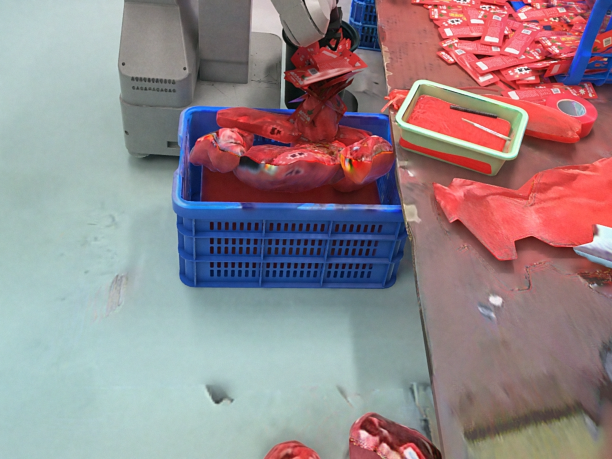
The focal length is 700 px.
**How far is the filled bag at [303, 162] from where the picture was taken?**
178 centimeters.

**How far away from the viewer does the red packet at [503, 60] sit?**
216 centimeters.

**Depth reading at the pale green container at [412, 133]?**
181 centimeters.

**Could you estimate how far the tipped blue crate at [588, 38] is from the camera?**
201 centimeters.

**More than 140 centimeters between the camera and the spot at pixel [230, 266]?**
Yes.

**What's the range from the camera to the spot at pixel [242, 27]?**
213 centimeters.

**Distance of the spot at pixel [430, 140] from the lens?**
180 centimeters.

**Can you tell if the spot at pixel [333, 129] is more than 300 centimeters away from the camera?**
No.

